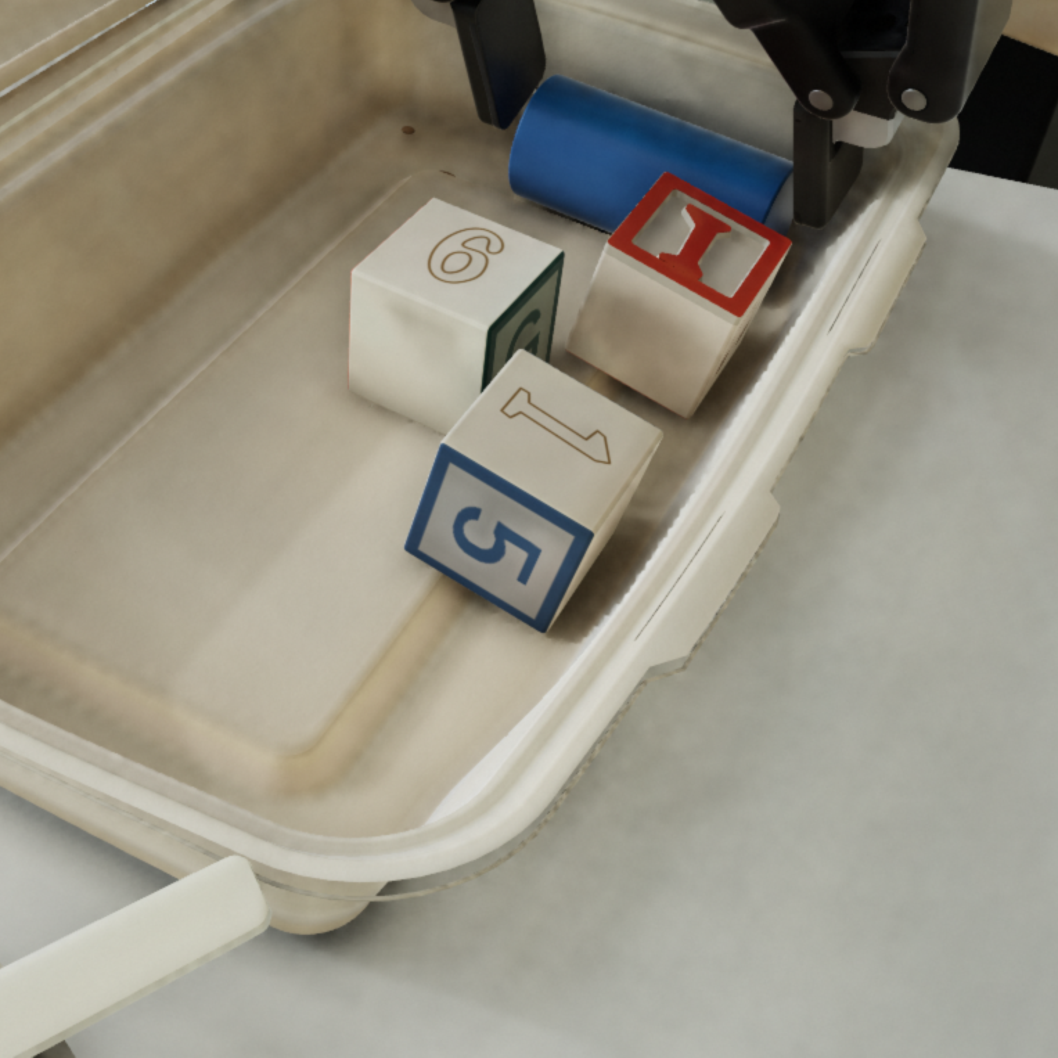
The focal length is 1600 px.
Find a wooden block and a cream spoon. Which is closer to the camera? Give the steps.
Wooden block: pixel (416, 324), depth ≈ 29.4 cm
Cream spoon: pixel (104, 972), depth ≈ 18.4 cm
Comparison: 18.4 < 29.4
Closer: cream spoon
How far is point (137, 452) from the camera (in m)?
0.297
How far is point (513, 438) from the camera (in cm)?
26.8
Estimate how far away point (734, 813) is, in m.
0.264
